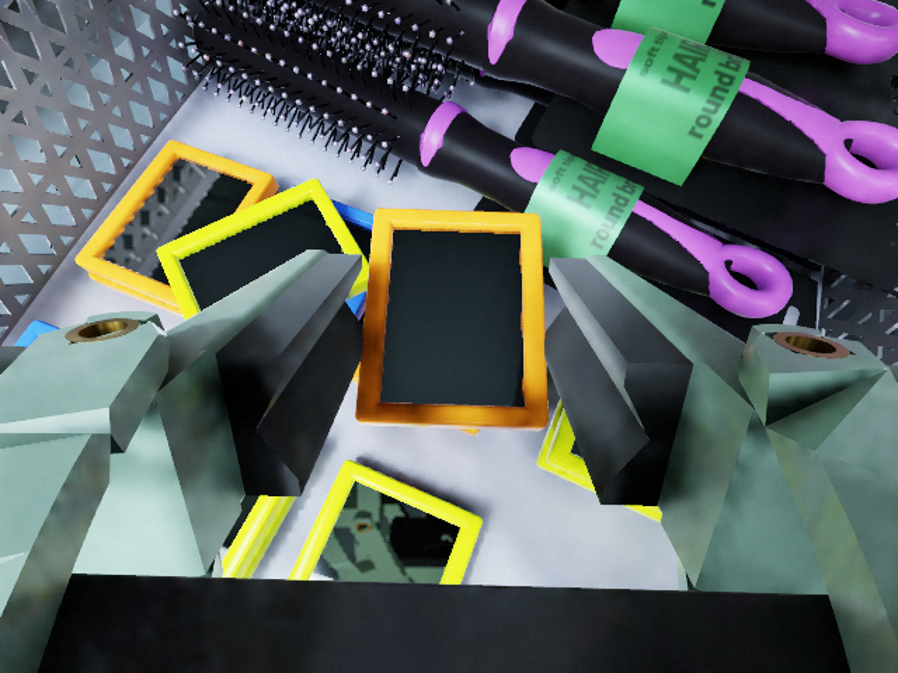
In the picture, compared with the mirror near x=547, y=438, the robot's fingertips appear higher.
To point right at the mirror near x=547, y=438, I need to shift 3 centimeters to the right and 4 centimeters down.
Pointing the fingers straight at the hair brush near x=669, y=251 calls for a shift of 6 centimeters to the right and 0 centimeters up.
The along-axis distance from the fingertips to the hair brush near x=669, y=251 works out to 4 centimeters.
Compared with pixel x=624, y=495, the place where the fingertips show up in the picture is higher.
